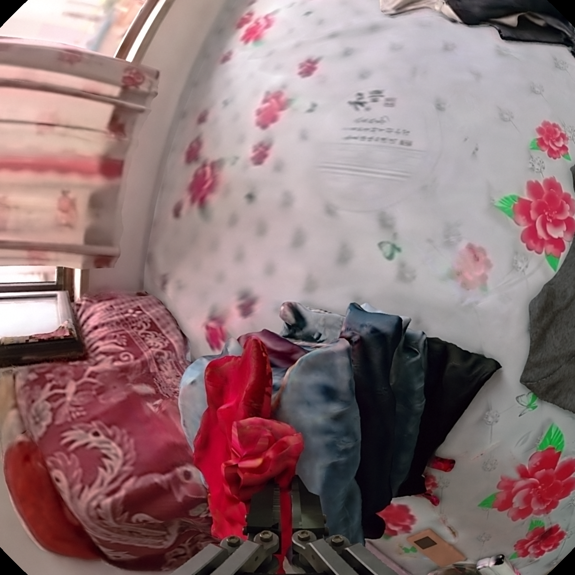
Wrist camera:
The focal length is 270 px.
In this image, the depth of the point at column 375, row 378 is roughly 267 mm.
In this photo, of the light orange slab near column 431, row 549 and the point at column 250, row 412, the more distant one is the light orange slab near column 431, row 549.
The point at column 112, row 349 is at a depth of 732 mm.
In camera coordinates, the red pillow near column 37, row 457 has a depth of 366 mm.
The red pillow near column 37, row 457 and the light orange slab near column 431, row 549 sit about 990 mm from each other.
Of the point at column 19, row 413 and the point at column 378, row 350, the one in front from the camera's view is the point at column 378, row 350.
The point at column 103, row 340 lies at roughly 759 mm from the camera.
